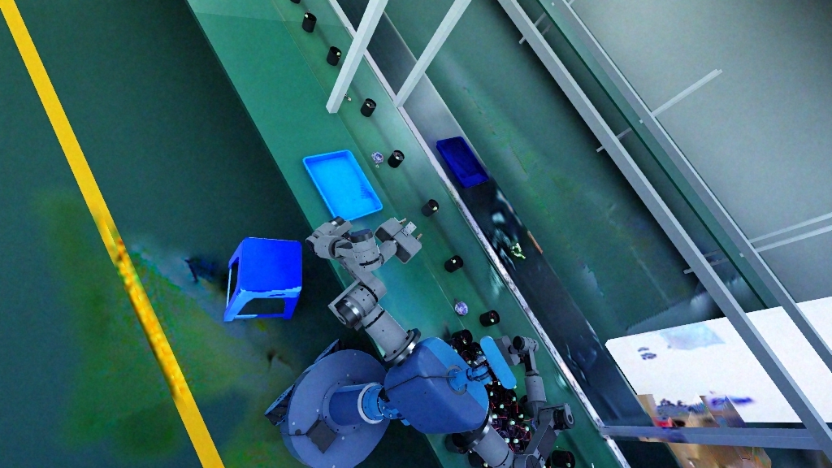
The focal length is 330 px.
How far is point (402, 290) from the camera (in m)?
1.655
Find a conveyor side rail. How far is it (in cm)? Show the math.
Position in the image: (580, 392)
Endpoints: (399, 107), (601, 427)
Apparent size = √((601 - 399)² + (427 - 107)²) = 378 px
Physical size ≈ 234.6 cm
Distance = focal length · physical size / apparent size = 330 · 234.6 / 378 = 204.8 cm
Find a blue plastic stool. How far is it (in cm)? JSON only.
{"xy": [275, 269], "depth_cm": 166.0}
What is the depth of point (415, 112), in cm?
234.1
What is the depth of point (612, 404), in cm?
207.9
